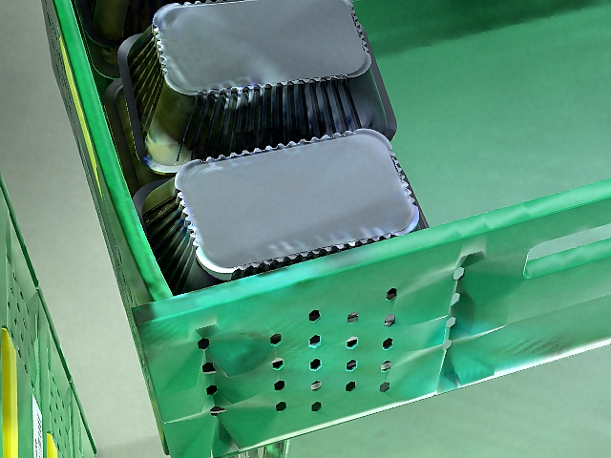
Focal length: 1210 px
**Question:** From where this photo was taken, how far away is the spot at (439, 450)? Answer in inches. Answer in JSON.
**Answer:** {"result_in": 46.2}

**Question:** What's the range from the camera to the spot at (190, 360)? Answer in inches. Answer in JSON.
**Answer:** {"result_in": 28.5}

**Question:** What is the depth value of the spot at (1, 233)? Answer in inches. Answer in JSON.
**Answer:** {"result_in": 37.9}

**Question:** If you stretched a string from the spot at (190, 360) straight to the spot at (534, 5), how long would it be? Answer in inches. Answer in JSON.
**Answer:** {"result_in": 20.3}

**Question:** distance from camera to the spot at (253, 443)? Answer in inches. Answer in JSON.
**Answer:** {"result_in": 32.3}

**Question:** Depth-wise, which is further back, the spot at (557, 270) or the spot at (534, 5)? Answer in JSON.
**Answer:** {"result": "spot at (534, 5)"}

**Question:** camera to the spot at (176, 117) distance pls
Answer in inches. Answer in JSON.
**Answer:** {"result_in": 30.7}

